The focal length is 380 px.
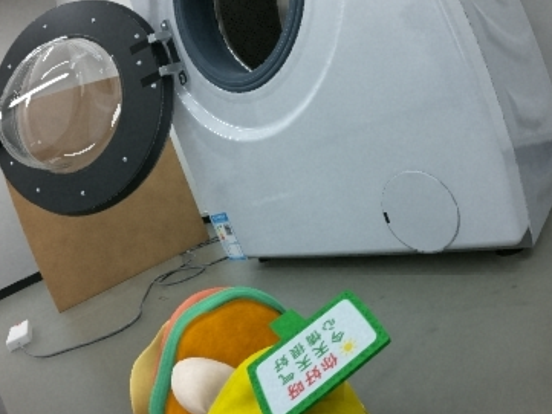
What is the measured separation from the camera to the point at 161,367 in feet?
0.584

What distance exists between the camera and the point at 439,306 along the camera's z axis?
35.8 centimetres

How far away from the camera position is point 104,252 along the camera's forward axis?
1183mm

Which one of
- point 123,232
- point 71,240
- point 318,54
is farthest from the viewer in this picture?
point 123,232

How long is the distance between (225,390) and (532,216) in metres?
0.386

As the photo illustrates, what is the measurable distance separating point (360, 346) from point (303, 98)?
419 mm

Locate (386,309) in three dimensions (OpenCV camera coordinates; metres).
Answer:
(0.122, 0.113, 0.400)

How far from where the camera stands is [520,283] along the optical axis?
32.5 centimetres

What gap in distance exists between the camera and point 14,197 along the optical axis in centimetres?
102.1

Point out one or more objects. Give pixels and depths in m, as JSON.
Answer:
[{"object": "open washing machine door", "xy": [69, 158], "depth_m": 0.630}, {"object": "filter cover", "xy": [419, 194], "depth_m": 0.397}, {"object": "white washing machine", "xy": [283, 107], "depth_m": 0.531}]

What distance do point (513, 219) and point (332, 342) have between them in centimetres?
29.1

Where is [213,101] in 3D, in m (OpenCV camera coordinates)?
(-0.111, -0.187, 0.653)

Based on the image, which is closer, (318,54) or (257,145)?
(318,54)

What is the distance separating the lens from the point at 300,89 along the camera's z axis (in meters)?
0.494

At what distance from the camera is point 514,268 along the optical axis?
14.12 inches

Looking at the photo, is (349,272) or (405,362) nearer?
(405,362)

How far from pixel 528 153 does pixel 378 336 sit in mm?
387

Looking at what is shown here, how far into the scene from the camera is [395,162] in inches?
16.04
